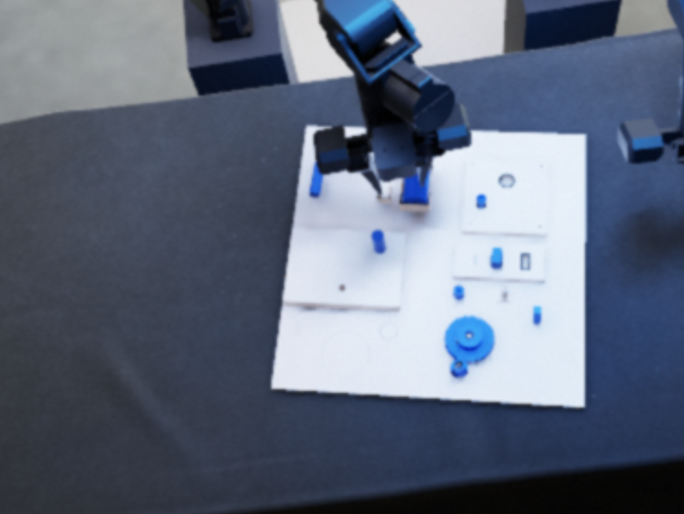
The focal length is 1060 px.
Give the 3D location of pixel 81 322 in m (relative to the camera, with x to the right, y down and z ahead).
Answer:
(-0.340, 0.085, 1.399)

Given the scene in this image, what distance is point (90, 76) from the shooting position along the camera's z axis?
2.504 metres

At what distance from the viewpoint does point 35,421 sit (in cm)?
134.6

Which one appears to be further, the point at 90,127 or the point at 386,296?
the point at 90,127

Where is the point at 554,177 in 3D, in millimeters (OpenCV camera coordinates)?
(283, -106, 1409)

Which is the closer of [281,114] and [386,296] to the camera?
[386,296]

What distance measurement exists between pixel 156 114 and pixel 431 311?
0.500 metres

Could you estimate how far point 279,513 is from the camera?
1.271 m

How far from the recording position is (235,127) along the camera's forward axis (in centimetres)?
150.4

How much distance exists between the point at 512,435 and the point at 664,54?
59.7 cm

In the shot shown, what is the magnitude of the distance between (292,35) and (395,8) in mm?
1090

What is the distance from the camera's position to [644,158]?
1196mm

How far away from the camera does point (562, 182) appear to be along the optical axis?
55.28 inches

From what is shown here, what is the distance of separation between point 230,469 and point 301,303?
0.735ft

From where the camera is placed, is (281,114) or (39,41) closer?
(281,114)

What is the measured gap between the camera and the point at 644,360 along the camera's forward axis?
1294 millimetres

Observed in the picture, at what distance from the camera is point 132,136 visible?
151.6 cm
